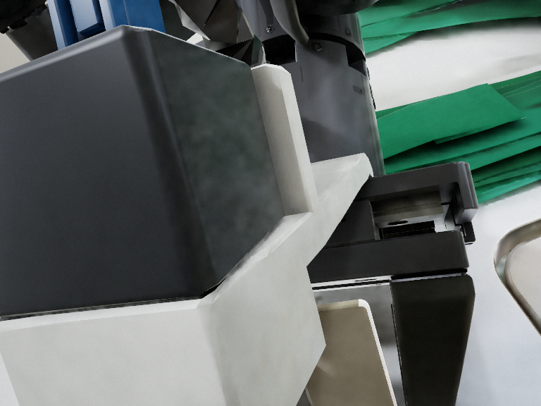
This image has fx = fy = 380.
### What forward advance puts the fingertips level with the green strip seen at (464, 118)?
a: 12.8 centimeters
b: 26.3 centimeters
a

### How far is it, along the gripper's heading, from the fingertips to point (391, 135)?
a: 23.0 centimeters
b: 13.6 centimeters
b

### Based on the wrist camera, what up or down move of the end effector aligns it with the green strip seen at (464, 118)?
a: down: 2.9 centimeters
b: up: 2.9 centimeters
b

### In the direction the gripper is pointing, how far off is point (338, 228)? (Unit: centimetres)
2.4 centimeters

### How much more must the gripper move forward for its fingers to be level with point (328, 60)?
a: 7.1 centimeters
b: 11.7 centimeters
a

